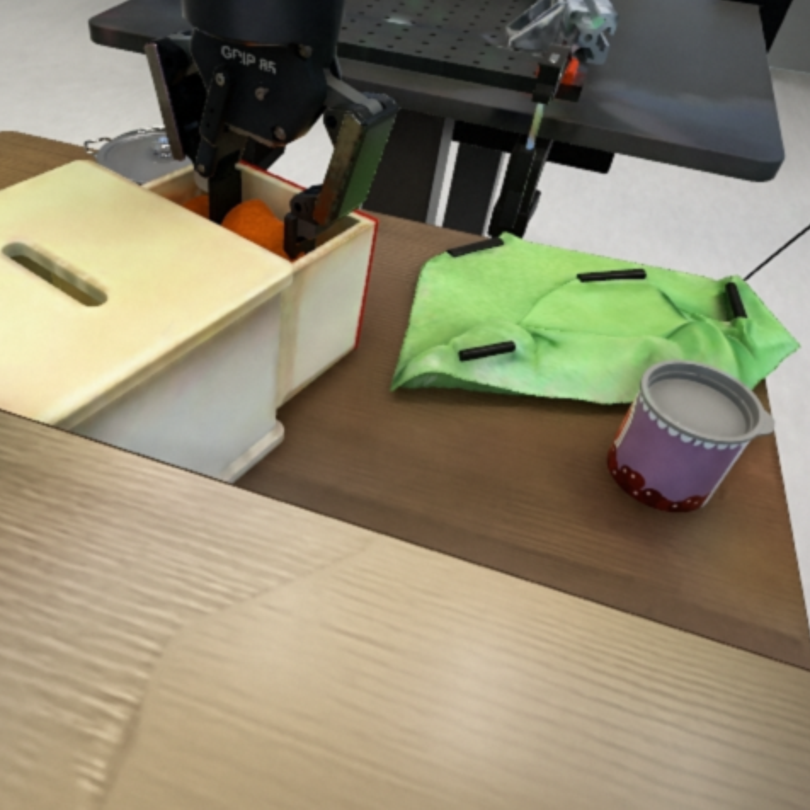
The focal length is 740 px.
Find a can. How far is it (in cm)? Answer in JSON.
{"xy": [708, 419], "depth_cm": 36.7}
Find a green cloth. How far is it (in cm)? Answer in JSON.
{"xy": [533, 336], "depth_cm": 45.0}
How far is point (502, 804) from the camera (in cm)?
15.6
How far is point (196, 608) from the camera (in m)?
0.184
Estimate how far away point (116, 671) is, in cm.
17.2
